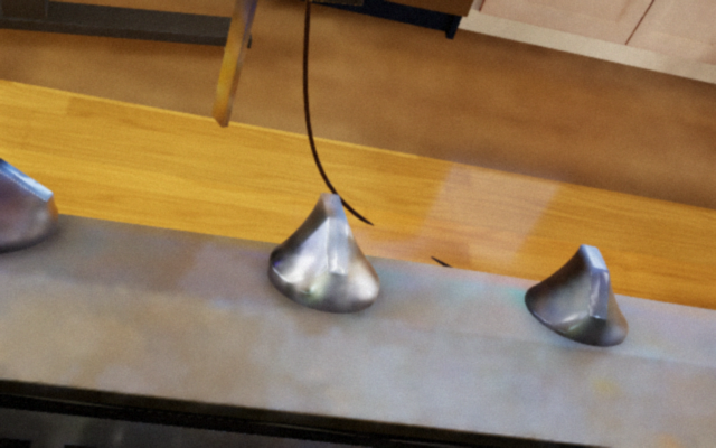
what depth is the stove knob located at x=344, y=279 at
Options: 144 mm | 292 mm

292 mm

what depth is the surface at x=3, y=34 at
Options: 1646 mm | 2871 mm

1646 mm

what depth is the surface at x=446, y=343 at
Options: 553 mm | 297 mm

297 mm

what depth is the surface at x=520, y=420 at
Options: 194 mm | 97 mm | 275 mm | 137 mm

275 mm

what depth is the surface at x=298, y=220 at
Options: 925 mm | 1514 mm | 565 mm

1514 mm

